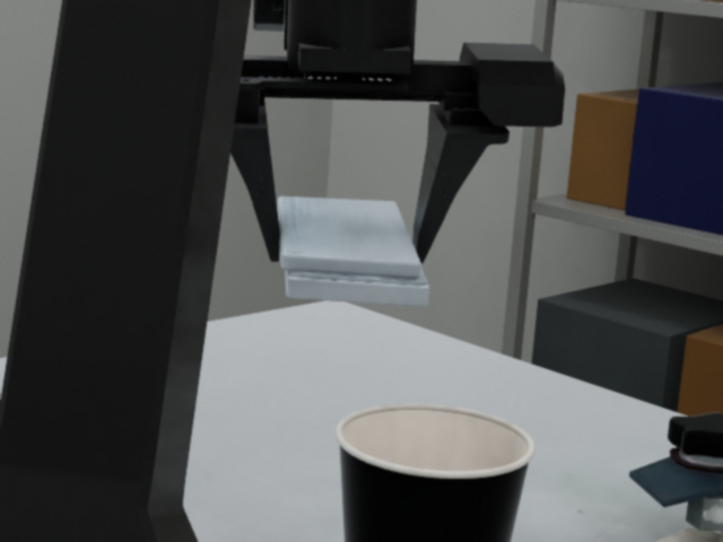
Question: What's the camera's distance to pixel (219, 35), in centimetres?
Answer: 34.9 centimeters

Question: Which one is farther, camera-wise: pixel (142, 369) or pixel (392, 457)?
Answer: pixel (392, 457)

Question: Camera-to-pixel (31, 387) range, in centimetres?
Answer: 33.6 centimeters

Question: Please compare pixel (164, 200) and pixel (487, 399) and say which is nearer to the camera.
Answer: pixel (164, 200)

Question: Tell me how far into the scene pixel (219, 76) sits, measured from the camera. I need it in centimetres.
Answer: 35.3 centimeters

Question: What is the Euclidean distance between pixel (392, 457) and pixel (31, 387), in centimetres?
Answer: 36.1 centimeters

